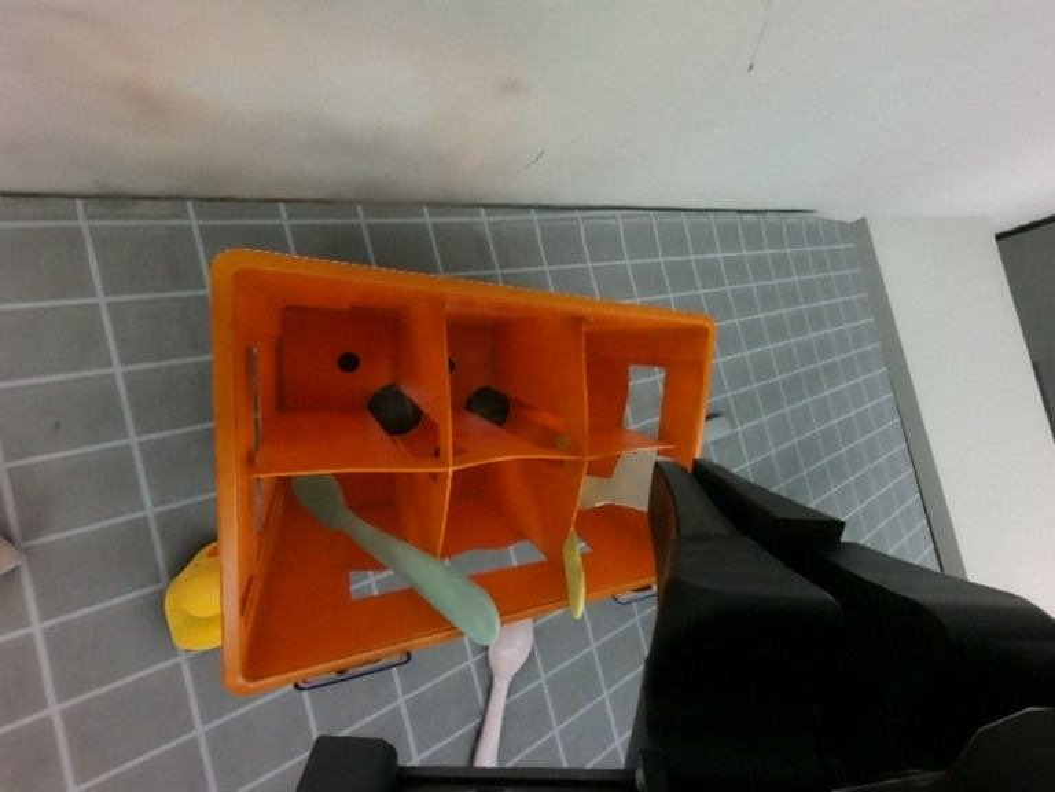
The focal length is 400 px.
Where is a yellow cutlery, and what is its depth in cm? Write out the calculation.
Position in the image: (572, 564)
Endpoints: (570, 536), (579, 615)
Span in the image = √((579 − 570)² + (615 − 536)²) = 80 px
True span ≈ 3.5 cm
Distance from the camera = focal length × true span ÷ span in the image = 400 × 3.5 ÷ 80 = 17.5 cm
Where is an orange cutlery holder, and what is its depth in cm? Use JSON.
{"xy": [569, 380], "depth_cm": 18.7}
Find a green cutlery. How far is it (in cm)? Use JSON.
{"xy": [331, 509], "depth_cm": 22.2}
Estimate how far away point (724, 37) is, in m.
0.231
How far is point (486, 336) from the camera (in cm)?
27.2
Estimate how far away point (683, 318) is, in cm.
18.3
